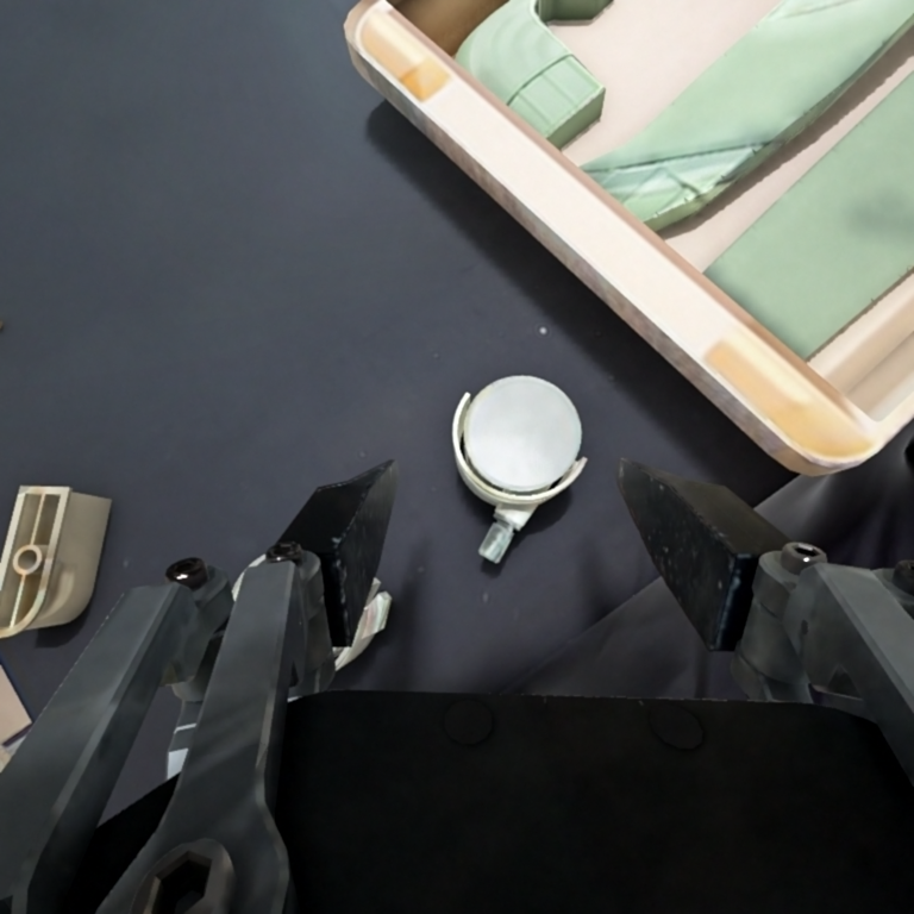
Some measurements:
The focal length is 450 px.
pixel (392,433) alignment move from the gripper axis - left: 46 mm, down: 13 mm
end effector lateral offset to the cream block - left: 179 mm
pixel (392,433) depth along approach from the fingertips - 66 mm
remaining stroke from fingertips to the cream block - 27 mm
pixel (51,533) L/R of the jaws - left
